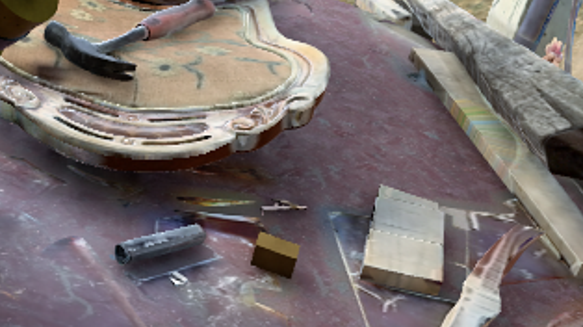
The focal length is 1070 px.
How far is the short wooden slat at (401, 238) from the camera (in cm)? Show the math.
Real span ~ 9.8 cm
Edges: (367, 231), (443, 247)
Apparent span = sqrt((443 - 367)**2 + (247 - 231)**2) = 78 px
Distance from the camera = focal length * real span / apparent span = 1070 * 9.8 / 78 = 134.4 cm
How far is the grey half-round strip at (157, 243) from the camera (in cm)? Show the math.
Real span ~ 11.0 cm
Edges: (115, 255), (205, 231)
Apparent span = sqrt((205 - 115)**2 + (255 - 231)**2) = 93 px
Distance from the camera = focal length * real span / apparent span = 1070 * 11.0 / 93 = 126.6 cm
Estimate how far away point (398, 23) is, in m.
2.030
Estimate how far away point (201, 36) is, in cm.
154.1
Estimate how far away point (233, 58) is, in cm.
145.1
